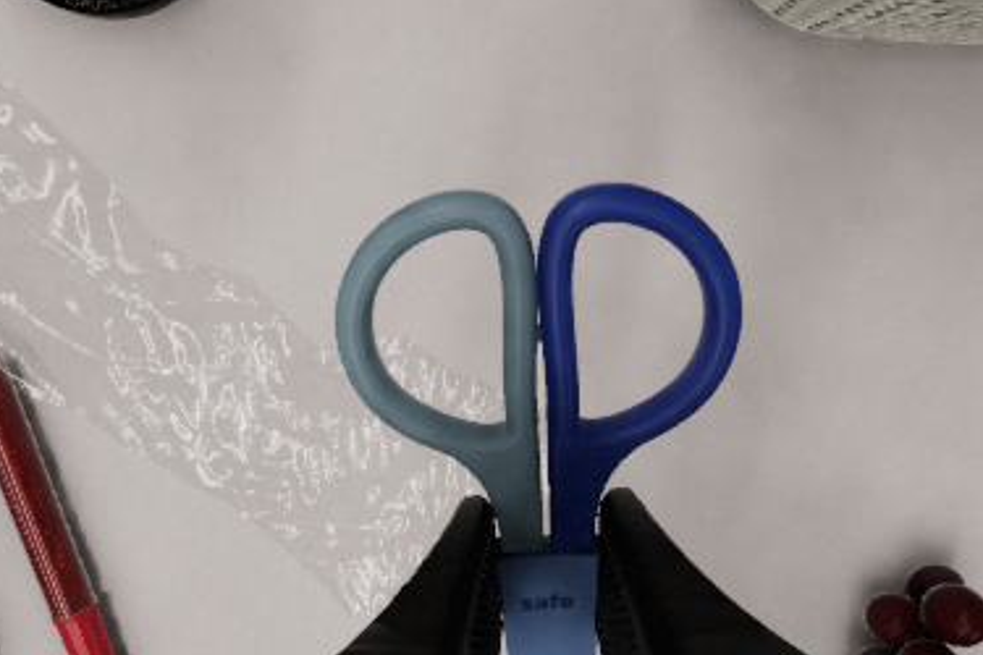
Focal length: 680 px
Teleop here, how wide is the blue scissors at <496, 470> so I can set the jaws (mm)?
50 millimeters or so.

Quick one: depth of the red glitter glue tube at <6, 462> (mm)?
It's 230 millimeters away.

